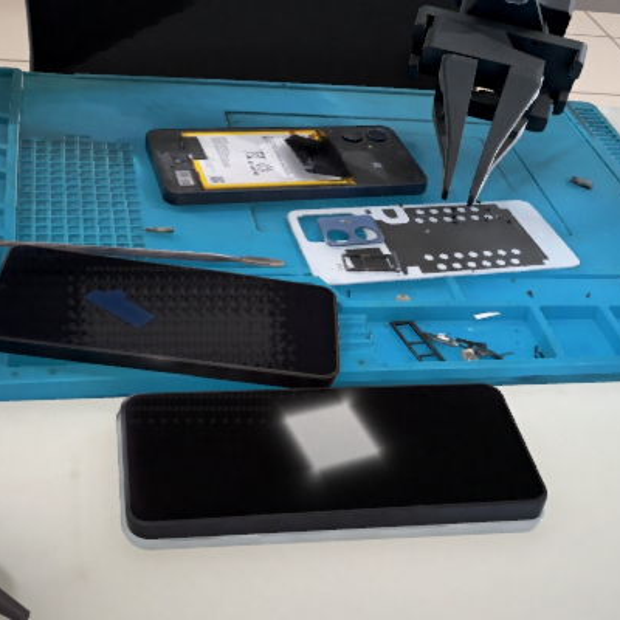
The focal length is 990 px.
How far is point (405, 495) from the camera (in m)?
0.401
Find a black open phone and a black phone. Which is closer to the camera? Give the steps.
Black open phone: pixel (351, 163), depth ≈ 61.1 cm
Black phone: pixel (110, 324), depth ≈ 44.9 cm
Compare the depths: 44.9 < 61.1
Closer: black phone
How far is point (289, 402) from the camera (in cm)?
43.3
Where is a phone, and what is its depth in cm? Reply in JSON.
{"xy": [186, 543], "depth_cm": 37.8}
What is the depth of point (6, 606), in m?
0.324
